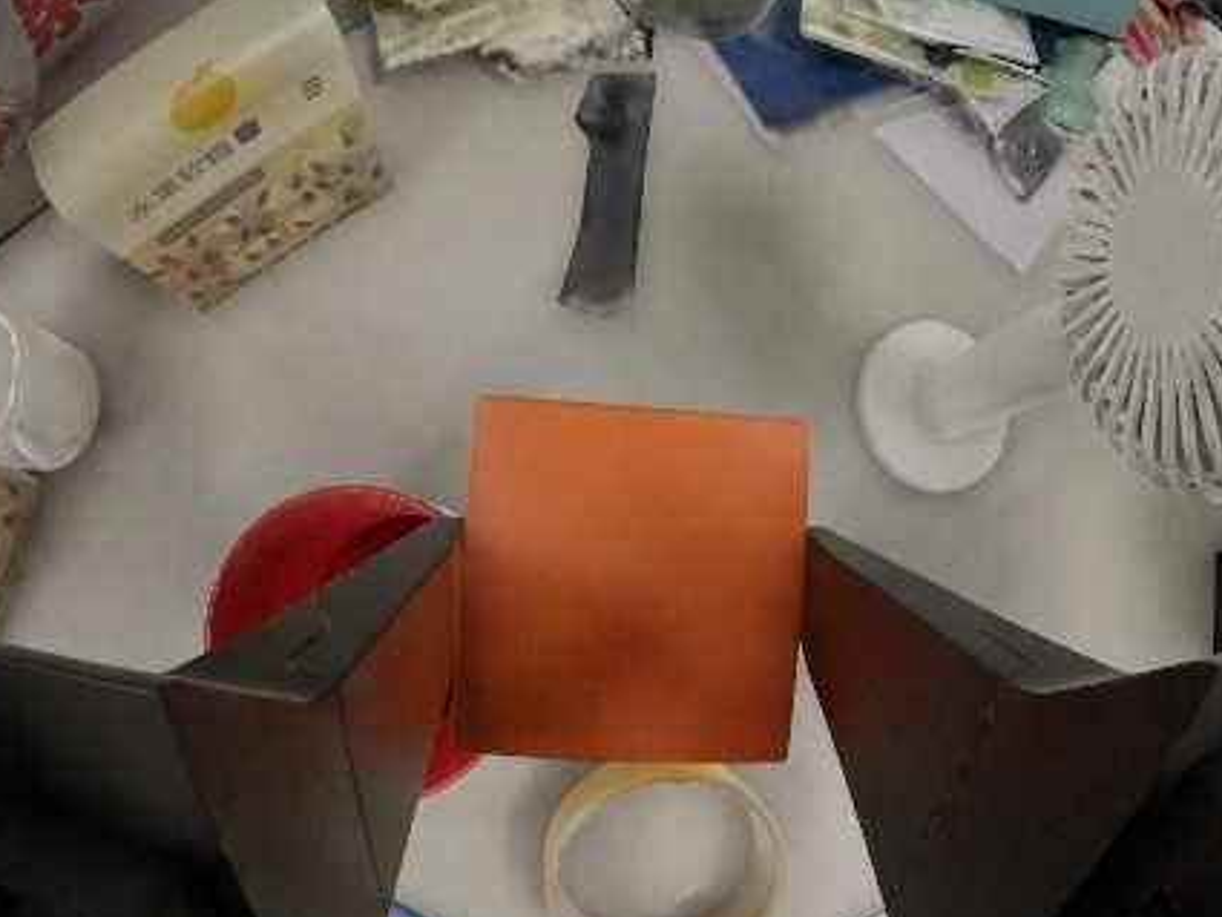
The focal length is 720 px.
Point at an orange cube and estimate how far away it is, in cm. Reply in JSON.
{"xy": [634, 538], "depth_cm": 10.0}
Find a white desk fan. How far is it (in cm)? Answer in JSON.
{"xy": [1217, 380], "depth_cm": 9.9}
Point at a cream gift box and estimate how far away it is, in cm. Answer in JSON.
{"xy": [260, 116], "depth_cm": 18.7}
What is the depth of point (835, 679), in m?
0.088
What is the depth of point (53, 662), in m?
0.032
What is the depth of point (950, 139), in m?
0.289
